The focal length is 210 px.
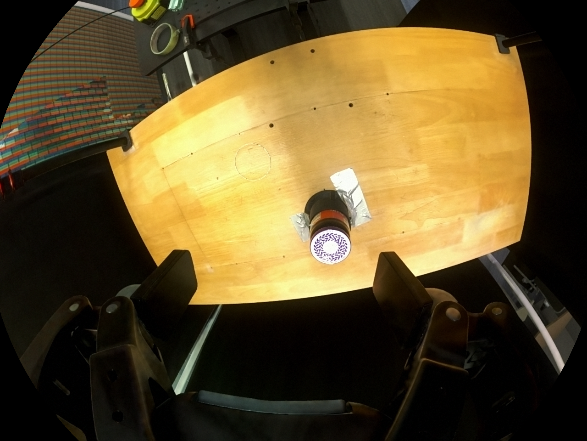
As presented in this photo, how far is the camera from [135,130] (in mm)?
415

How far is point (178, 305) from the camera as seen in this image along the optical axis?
7.2 centimetres

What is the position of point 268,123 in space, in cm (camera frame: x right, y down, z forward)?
(-4.8, -19.0, 38.4)

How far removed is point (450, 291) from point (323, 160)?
75.6cm

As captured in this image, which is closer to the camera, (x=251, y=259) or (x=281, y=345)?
(x=251, y=259)

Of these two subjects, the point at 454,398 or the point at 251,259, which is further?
the point at 251,259

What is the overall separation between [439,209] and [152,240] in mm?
797

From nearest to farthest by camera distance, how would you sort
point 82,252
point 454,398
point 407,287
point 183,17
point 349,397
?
point 454,398 → point 407,287 → point 183,17 → point 82,252 → point 349,397

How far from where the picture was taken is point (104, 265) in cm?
46.9

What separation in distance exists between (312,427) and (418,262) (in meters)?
0.556

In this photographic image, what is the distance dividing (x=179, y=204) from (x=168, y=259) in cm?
48.3

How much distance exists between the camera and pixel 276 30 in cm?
90.4

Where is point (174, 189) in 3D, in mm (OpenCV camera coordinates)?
(-303, -77, 475)

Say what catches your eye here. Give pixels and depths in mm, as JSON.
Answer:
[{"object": "beige tape roll", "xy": [174, 42], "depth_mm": 309}]

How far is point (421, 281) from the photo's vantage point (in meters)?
0.773

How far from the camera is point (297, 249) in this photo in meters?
0.500

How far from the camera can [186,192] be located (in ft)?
1.553

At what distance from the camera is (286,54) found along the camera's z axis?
319 mm
